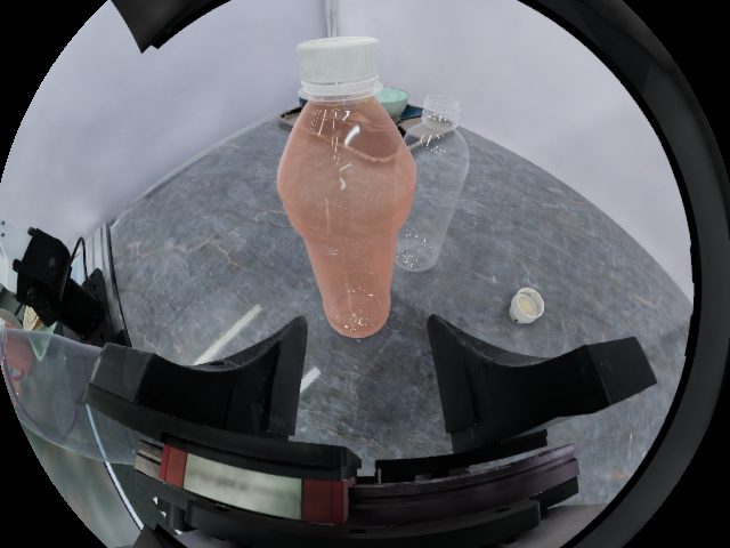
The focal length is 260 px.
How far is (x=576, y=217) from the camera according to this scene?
333 mm

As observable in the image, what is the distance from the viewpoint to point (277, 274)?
27.7cm

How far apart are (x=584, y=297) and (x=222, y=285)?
45.2 centimetres

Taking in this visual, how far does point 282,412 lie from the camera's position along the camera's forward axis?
99 millimetres

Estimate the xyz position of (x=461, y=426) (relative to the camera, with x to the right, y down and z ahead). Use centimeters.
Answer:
(4.1, 6.5, 9.2)

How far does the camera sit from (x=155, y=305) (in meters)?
0.254

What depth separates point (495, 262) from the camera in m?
0.283

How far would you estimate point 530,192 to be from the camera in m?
0.360

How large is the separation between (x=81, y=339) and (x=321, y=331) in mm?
358

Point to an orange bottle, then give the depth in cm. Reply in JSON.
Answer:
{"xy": [353, 214], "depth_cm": 9.7}

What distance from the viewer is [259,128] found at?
49.2 centimetres

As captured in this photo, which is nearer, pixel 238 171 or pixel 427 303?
pixel 427 303

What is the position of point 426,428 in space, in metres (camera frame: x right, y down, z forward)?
(0.052, 0.132, 0.190)

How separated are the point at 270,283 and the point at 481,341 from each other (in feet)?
0.760

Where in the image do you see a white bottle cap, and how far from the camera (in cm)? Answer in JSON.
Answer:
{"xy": [364, 54], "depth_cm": 6.3}

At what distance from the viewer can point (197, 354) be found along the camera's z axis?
8.83 inches

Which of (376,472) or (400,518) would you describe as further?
(376,472)

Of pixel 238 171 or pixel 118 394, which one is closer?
pixel 118 394

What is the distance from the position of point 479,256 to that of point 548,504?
0.959 feet
